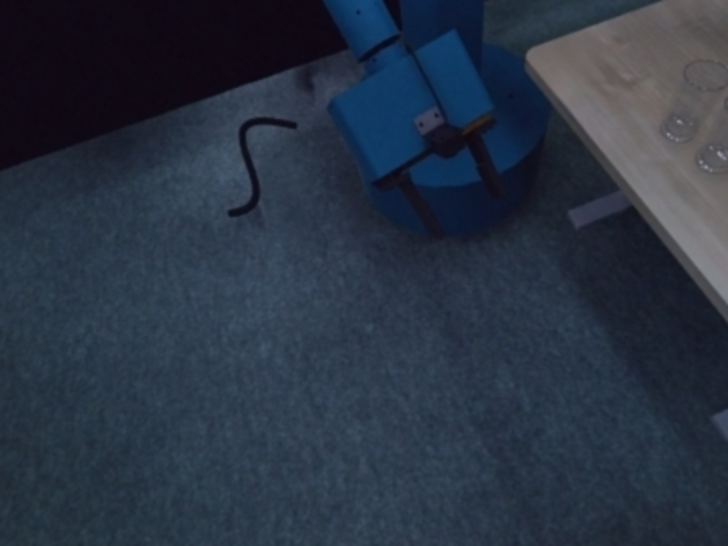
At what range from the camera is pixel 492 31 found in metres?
1.83

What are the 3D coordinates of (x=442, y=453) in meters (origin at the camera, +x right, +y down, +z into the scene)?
(0.191, 0.435, 1.133)

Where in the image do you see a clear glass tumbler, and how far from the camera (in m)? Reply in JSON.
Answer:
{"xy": [727, 127], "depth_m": 0.615}

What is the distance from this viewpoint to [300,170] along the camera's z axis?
1.65m

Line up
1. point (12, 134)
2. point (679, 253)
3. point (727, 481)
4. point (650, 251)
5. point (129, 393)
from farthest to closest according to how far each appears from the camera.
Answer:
point (12, 134), point (129, 393), point (650, 251), point (727, 481), point (679, 253)

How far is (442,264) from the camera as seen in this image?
1379 millimetres

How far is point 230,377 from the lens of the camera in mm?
1333

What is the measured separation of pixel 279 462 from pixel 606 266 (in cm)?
101.3

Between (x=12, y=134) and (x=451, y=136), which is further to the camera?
(x=12, y=134)

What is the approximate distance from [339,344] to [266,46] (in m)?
0.93

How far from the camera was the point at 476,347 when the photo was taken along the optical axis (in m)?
1.24

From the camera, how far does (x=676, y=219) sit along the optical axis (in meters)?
0.66

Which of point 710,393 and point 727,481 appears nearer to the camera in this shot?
point 727,481

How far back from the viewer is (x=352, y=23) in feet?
1.44

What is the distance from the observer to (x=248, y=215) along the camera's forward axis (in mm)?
1597

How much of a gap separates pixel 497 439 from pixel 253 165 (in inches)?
46.39

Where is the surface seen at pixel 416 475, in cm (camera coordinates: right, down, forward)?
(12.6, 47.9, 112.2)

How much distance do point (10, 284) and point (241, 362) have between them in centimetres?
86.5
